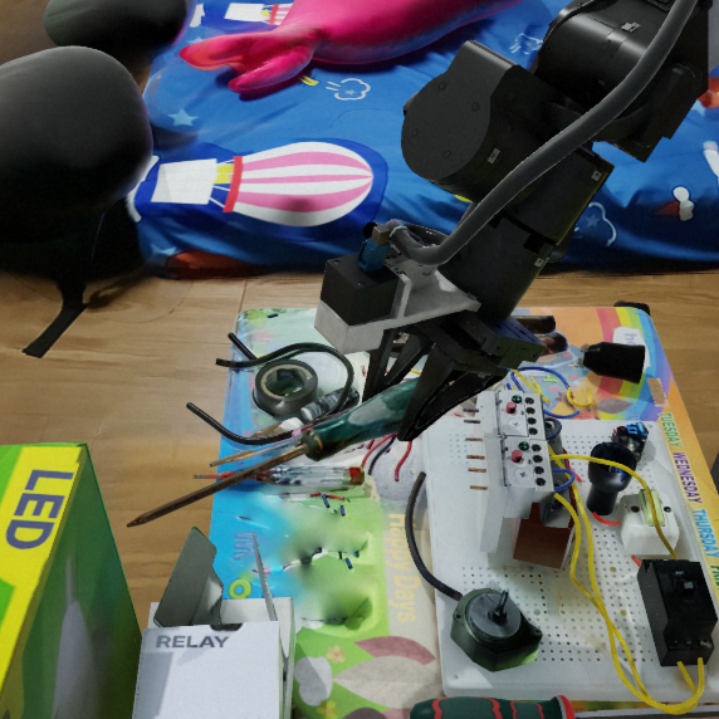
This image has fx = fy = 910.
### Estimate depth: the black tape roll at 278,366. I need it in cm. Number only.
79.8

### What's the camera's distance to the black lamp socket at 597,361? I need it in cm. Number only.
79.5

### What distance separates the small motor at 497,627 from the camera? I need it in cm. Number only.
57.7

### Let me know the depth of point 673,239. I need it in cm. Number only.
140.6

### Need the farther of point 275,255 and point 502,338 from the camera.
point 275,255

